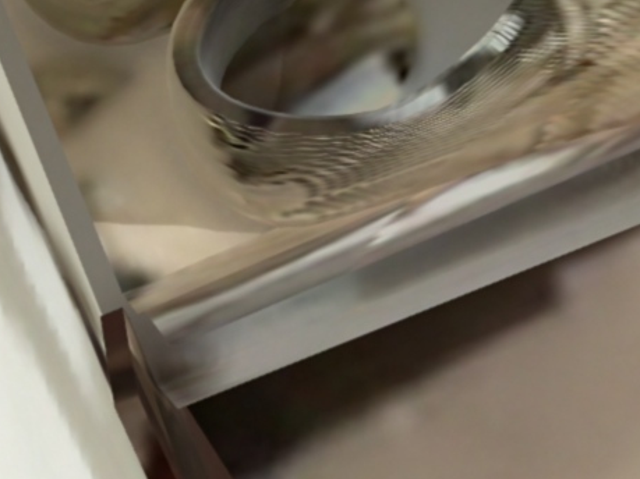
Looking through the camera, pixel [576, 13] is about 42 inches away.
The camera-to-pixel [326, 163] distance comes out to 44 inches.
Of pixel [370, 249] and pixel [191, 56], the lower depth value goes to pixel [191, 56].
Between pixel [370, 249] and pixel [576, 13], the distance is 8 inches.
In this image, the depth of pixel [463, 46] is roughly 45 inches.
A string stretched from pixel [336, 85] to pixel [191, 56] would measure 3 inches.
